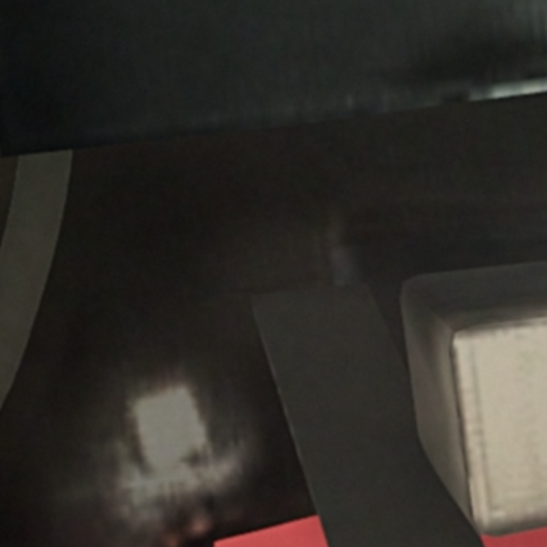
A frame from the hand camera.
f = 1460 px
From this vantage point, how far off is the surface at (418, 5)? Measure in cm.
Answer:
Looks like 20.3 centimetres.
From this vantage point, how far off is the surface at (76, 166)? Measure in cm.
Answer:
25.2 centimetres.
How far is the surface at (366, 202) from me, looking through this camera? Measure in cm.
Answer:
Looks like 25.3 centimetres.
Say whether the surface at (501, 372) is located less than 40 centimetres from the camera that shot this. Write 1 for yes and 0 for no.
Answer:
1
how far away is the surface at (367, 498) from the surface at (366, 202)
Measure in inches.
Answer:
2.6 inches or so.
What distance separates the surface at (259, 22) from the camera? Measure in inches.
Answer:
That's 7.9 inches.
